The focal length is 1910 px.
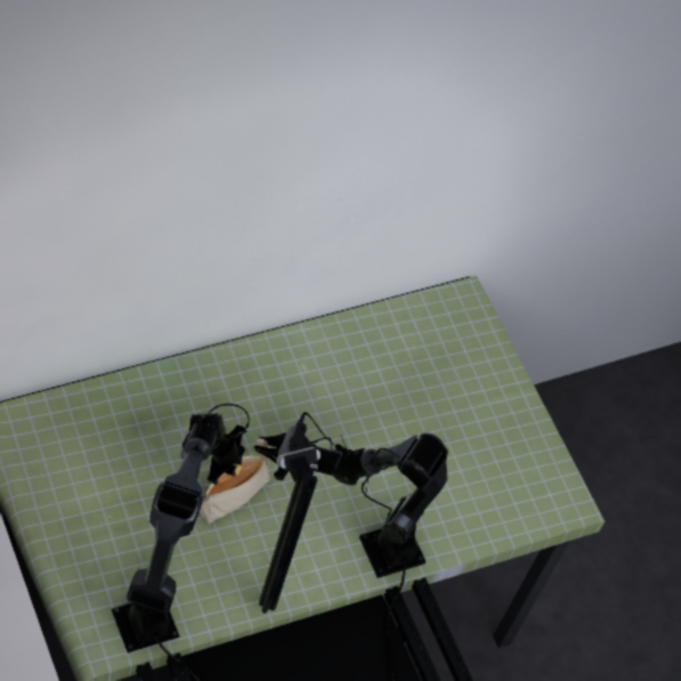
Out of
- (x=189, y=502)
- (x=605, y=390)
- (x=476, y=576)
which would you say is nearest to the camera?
(x=189, y=502)

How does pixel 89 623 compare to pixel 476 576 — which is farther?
pixel 476 576

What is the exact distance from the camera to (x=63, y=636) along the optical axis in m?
4.248

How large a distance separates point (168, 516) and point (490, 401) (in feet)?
3.635

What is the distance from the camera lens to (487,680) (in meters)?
5.177

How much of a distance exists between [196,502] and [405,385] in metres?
0.925

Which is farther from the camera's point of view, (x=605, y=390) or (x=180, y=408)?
(x=605, y=390)

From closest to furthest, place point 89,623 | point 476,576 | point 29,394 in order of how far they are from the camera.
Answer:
point 89,623 → point 29,394 → point 476,576

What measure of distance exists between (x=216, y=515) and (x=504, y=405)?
82.0 centimetres

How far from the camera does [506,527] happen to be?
180.21 inches

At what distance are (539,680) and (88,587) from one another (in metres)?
1.472

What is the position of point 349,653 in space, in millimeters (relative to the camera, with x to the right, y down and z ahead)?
(20, 713, 4358)

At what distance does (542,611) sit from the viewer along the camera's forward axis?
5.322 m

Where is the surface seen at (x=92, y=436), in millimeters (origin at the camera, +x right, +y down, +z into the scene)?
(-586, 228, 4521)

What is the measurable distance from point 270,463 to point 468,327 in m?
0.673

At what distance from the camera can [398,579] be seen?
4451 mm

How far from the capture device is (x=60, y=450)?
14.721 ft

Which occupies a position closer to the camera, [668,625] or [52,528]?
[52,528]

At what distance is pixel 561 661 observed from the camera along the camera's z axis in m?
5.246

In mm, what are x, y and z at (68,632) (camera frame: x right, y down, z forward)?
(-602, 647, 4241)

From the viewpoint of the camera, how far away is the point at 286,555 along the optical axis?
4.130 meters

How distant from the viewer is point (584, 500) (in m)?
4.656

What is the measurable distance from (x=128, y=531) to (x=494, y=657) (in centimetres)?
129.3
